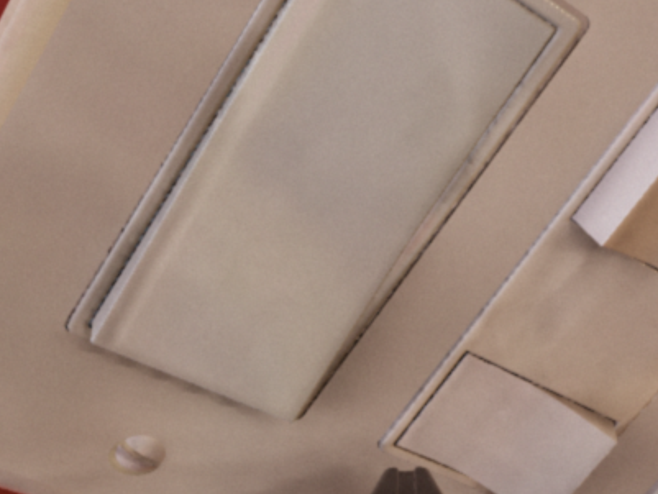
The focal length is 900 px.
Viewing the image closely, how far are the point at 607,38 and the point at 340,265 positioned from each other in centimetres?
4.2

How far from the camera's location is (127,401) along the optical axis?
12.1 cm

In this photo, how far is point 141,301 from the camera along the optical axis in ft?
0.358

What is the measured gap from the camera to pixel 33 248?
10.9cm

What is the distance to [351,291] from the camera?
113mm

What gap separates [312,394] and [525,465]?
3.5cm

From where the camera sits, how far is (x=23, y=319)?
0.113 m

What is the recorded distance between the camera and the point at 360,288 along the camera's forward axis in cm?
11.3

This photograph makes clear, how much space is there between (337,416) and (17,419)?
0.042 meters

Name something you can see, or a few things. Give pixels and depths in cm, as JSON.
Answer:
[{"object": "light switch", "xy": [630, 314], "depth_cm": 12.3}]

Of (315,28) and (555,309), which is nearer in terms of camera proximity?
(315,28)

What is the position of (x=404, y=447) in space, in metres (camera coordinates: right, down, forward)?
(0.011, 0.029, 0.131)

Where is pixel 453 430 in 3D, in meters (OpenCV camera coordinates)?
(0.018, 0.027, 0.130)

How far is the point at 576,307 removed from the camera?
0.399ft

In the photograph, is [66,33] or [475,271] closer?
[66,33]

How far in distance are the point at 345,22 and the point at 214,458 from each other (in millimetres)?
64

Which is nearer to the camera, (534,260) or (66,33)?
(66,33)

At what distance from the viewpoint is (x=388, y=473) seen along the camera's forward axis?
116 millimetres
